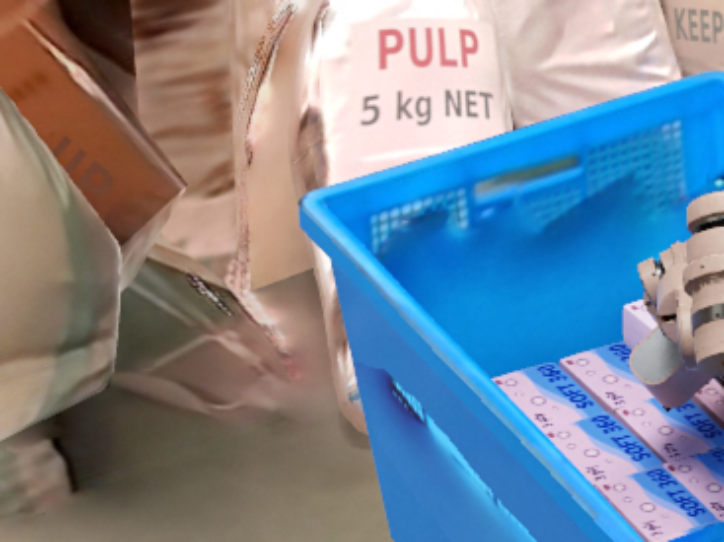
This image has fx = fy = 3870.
Between the tissue pack located at column 683, row 428 and the surface at column 610, row 146, the distance is 0.34 m.
A straight line from the surface at column 699, row 284 to the surface at column 559, row 263 would be 1.04 m long.
From the viewpoint of this photo, the tissue pack located at column 683, row 428 is 4.33 m away.
Measured from the camera, the surface at column 608, row 217 is 4.46 m away.
Of the surface at column 610, row 146 and the surface at column 444, row 123, the more distant from the viewpoint is the surface at column 444, row 123.
The surface at column 699, row 284 has a depth from the camera of 3.41 m.
The real-world distance between the surface at column 608, row 217 and the surface at column 444, row 123 is approximately 0.83 m.
From the surface at column 490, row 123 to the surface at column 373, row 64 it is 0.20 m.
